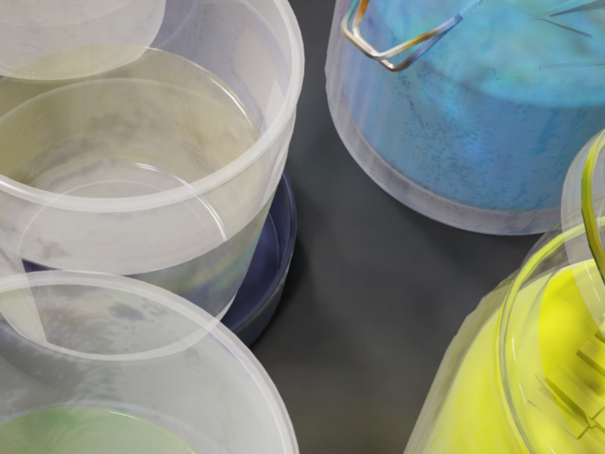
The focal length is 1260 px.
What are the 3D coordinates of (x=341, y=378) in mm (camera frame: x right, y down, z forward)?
(12, 47, 389)

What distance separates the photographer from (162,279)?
0.32 meters

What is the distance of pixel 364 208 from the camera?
16.73 inches

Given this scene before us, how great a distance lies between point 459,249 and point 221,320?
0.09 m

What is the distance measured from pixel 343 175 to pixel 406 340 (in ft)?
0.22

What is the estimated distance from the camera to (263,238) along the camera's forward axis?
0.41m

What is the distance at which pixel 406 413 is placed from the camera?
15.12 inches

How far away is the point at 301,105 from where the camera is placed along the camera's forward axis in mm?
447

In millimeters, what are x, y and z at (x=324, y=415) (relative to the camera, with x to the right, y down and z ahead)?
(7, 57, 381)

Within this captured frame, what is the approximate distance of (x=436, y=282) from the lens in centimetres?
41.2

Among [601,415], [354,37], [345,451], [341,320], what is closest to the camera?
[601,415]

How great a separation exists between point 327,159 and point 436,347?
0.08 m

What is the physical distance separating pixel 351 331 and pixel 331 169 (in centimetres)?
6.3

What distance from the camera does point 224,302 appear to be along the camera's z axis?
1.212ft

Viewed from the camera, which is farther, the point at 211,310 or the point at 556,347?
the point at 211,310

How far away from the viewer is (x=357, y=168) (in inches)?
17.10

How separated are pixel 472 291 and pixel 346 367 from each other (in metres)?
0.05

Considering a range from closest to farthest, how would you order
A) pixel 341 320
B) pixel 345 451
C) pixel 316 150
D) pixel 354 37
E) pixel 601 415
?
pixel 601 415
pixel 354 37
pixel 345 451
pixel 341 320
pixel 316 150

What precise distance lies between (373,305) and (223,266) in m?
0.08

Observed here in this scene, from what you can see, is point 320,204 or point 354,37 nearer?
point 354,37

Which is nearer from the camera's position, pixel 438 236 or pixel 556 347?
pixel 556 347

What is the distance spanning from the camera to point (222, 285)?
0.35 meters

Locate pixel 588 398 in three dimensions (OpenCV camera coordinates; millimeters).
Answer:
(64, 38, 281)
